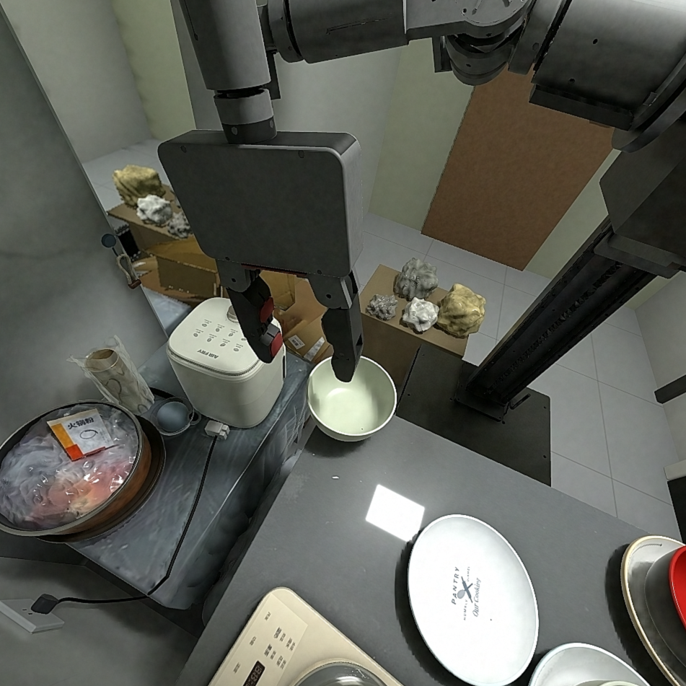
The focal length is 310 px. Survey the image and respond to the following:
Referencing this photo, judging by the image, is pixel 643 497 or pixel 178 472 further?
pixel 643 497

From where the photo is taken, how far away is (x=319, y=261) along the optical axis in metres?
0.298

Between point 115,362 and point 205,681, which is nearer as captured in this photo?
point 205,681

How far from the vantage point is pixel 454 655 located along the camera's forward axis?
0.365 metres

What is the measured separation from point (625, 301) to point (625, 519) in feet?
4.022

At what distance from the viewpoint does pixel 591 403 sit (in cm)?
166.6

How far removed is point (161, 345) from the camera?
3.006 feet

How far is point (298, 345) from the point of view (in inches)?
39.66

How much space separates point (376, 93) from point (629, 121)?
5.876 ft

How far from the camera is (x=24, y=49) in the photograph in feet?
1.380

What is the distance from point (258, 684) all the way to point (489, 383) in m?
0.953

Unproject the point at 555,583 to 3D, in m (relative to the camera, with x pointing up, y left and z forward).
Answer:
(-0.345, -0.305, 0.439)

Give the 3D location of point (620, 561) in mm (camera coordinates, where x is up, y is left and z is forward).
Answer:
(-336, -427, 468)

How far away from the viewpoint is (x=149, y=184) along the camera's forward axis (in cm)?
66.6

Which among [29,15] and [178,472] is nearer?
[29,15]

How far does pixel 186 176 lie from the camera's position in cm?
27.9

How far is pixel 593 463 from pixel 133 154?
2.041m
